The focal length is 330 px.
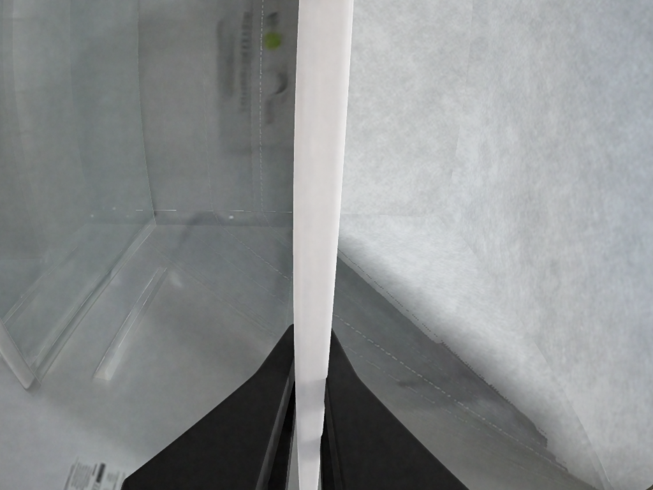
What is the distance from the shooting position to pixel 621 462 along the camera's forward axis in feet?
0.432

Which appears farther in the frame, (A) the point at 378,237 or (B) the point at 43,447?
(A) the point at 378,237

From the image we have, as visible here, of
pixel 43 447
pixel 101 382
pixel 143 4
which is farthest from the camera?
pixel 143 4

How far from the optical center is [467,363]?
257 mm

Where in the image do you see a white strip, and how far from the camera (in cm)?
(316, 269), 5.6 cm

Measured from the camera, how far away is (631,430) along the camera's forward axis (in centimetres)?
13.3

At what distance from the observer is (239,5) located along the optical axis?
330 mm

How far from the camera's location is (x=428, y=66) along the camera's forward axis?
0.374 m

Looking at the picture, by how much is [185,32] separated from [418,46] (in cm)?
29.9

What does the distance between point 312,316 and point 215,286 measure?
0.299m

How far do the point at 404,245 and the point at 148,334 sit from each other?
1.053 feet

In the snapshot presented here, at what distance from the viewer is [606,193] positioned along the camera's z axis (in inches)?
7.28

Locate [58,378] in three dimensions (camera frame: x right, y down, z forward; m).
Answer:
(-0.228, 0.114, 0.203)

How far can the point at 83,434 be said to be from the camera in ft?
0.552

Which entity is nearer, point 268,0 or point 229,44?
point 268,0

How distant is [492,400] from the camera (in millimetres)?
222

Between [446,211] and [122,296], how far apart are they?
0.441 meters

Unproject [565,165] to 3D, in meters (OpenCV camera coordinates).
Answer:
(0.206, -0.069, 0.232)
